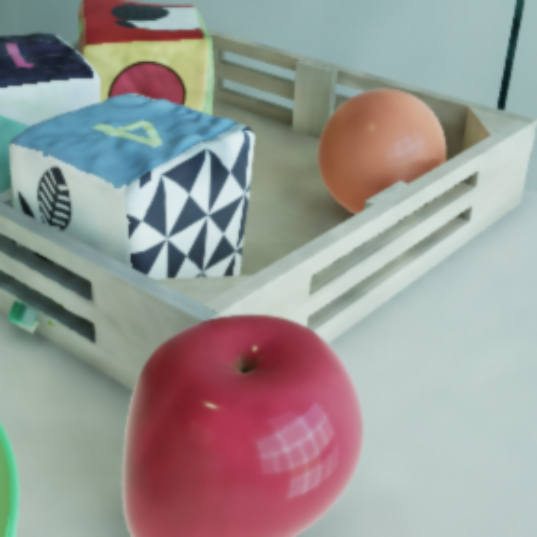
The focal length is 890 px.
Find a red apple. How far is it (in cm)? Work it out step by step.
Position in the image: (209, 442)
Edges: (127, 426), (363, 426)
Size in pixels = 363 - 127 = 236 px
Physical size ≈ 7.1 cm
Distance = focal length * physical size / size in pixels = 890 * 7.1 / 236 = 26.8 cm
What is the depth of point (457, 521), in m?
0.32
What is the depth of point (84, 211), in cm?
36.9
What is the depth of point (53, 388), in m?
0.37
